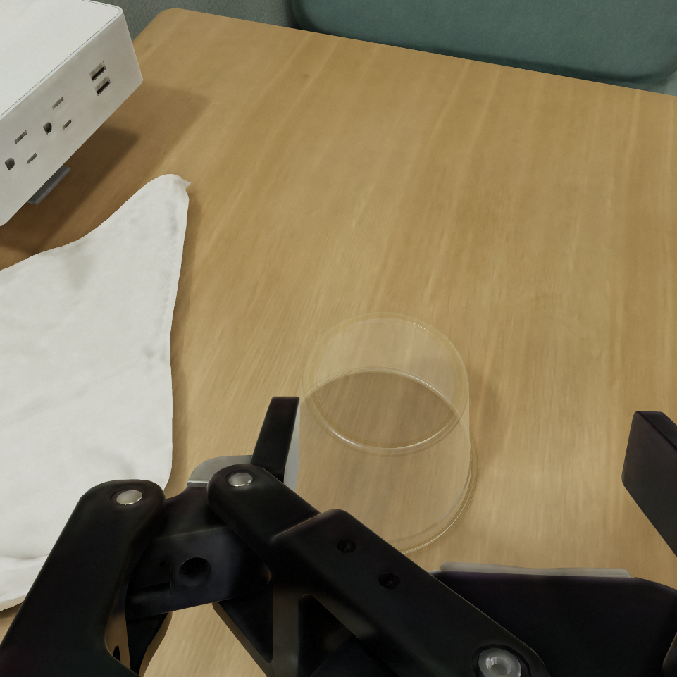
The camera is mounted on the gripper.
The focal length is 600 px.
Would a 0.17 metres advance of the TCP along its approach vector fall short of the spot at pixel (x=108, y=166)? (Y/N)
Y

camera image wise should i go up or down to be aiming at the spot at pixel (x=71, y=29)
up

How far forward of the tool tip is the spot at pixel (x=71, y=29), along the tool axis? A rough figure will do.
0.20 metres

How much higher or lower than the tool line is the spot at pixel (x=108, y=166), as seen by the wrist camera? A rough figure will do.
up by 0.05 metres

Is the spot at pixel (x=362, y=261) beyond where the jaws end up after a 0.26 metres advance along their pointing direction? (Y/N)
N

